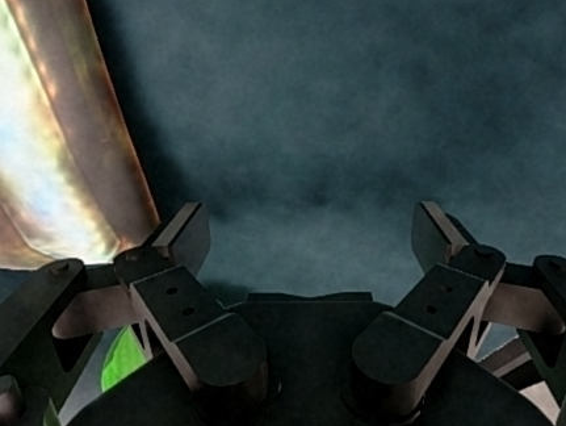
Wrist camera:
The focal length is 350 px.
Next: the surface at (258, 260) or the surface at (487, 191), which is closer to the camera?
surface at (487, 191)
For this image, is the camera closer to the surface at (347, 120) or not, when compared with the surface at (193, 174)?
Yep
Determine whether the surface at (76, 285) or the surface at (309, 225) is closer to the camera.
surface at (76, 285)
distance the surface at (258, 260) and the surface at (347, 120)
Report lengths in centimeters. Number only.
8.9
